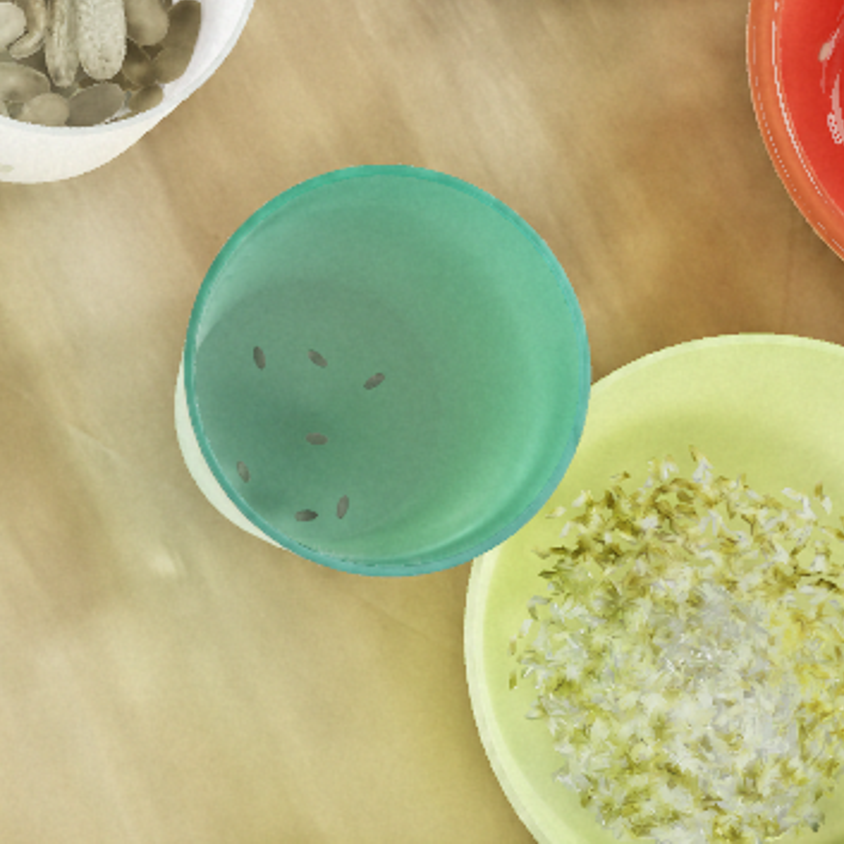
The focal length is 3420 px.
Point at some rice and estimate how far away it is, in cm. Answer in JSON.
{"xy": [792, 665], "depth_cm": 70.2}
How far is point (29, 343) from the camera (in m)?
0.700
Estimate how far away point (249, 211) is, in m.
0.709
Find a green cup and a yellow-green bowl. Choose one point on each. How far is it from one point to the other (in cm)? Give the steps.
Green cup: pixel (350, 338), depth ~ 70.5 cm
Yellow-green bowl: pixel (828, 402), depth ~ 69.0 cm
Difference in the image plane ~ 9.6 cm
Depth difference = 70.5 - 69.0 = 1.5 cm
Straight-line distance = sqrt(difference in the image plane**2 + depth difference**2) = sqrt(9.6**2 + 1.5**2) = 9.7 cm
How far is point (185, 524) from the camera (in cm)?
69.9
